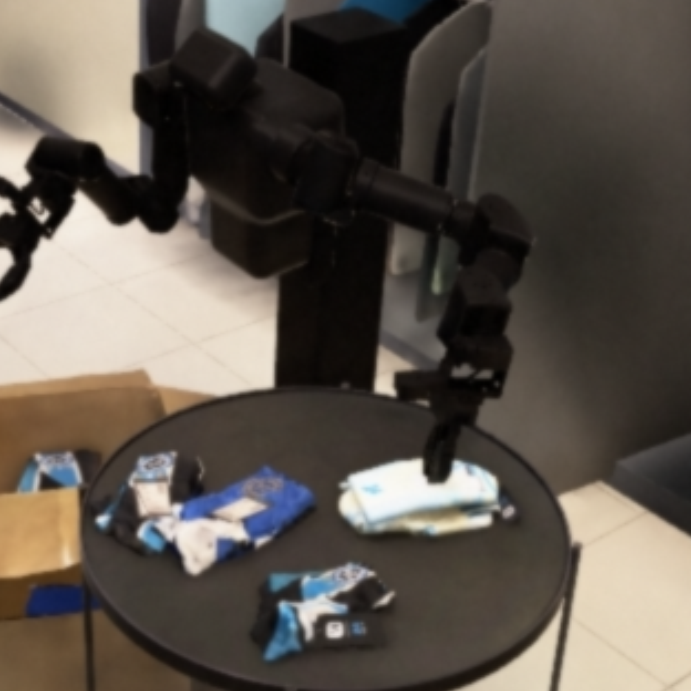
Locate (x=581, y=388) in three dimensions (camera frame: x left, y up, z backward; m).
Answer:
(-0.576, -0.107, -3.530)

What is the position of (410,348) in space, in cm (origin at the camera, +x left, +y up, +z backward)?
(-19.2, -1.2, -427.2)

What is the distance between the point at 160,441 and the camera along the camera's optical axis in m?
2.51

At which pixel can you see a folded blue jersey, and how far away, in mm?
[262,494], 2341 mm

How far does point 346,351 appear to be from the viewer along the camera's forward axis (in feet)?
9.99

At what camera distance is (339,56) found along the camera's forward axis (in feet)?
8.78

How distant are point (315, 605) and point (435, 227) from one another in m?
0.74

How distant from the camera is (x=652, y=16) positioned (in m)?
3.07

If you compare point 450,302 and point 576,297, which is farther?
point 576,297

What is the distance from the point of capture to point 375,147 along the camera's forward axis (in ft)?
9.32

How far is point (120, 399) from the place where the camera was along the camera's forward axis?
288.5 cm

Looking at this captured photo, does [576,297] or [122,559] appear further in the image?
[576,297]

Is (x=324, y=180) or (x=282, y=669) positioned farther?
(x=324, y=180)

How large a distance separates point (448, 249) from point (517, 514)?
1.46m

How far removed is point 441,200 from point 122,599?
885mm

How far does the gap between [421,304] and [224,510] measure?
5.441ft

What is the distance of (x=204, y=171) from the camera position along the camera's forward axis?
8.963 feet

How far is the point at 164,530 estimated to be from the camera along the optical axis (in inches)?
89.32
